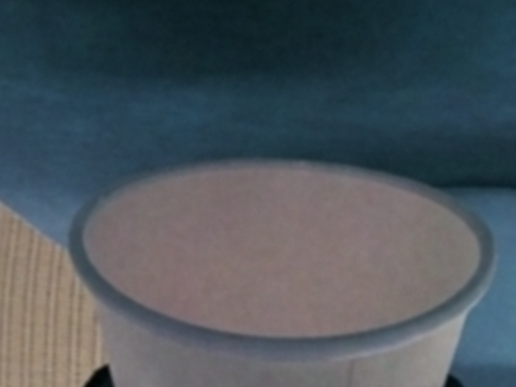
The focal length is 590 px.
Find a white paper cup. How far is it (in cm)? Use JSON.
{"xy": [262, 321], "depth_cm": 14.4}
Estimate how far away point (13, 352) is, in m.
1.340
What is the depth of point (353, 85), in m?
0.140
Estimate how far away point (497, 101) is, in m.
0.144
